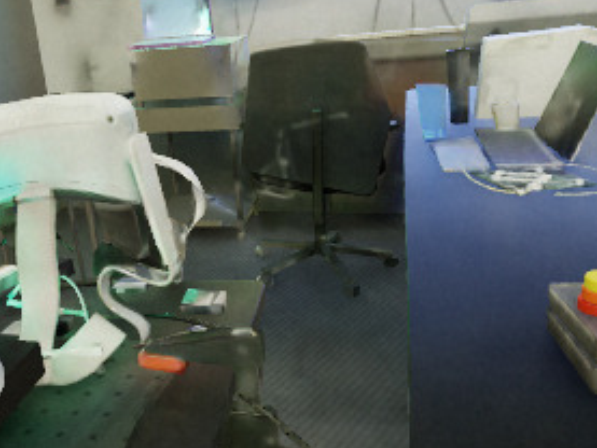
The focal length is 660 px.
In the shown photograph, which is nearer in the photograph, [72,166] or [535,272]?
[72,166]

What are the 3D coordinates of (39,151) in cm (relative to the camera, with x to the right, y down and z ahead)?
(-20.2, -5.7, 49.4)

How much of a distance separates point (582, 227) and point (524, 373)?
0.45m

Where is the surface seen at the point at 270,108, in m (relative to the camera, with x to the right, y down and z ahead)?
(-0.093, -0.361, 2.090)

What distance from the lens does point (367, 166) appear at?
2.12 meters

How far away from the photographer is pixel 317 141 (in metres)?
2.07

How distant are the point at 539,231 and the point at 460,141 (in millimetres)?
562

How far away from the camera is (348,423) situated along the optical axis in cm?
180.6

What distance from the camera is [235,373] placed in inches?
20.64

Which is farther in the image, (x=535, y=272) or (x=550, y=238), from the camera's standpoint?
(x=550, y=238)

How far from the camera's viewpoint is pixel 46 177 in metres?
0.50

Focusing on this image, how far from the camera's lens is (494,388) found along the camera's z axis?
0.69 metres

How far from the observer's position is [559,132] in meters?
1.51

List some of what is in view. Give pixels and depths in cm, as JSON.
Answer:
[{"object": "light blue panel", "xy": [436, 128], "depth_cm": 164.7}, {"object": "chair", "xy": [339, 134], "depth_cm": 209.2}, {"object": "white curved gadget", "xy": [184, 231], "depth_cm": 63.1}]

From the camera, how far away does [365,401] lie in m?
1.90

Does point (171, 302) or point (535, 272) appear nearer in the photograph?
point (171, 302)

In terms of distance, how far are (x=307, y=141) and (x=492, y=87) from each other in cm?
56.2

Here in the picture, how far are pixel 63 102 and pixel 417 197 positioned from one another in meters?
0.86
